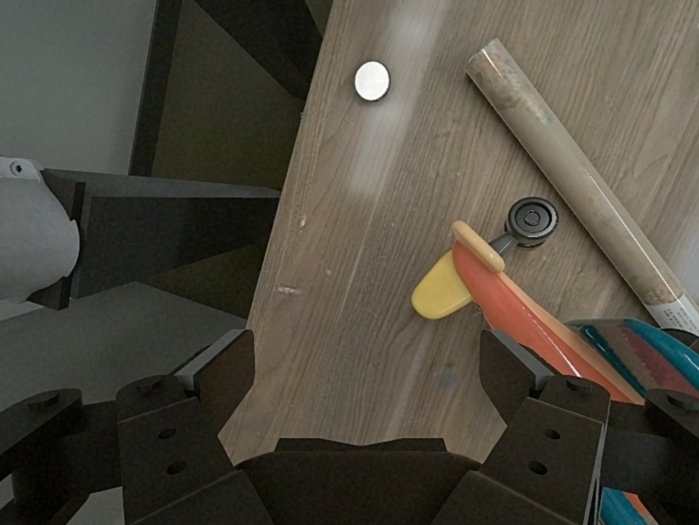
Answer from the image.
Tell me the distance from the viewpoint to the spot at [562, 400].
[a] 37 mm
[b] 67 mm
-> b
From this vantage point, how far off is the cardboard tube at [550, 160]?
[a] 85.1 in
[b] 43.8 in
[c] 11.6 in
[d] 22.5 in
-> c
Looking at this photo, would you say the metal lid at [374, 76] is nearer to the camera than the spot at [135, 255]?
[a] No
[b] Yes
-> b
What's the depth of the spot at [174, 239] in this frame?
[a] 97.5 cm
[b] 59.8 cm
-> b
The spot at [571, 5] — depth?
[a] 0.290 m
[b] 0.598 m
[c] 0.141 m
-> a
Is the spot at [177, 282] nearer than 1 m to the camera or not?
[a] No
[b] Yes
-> a
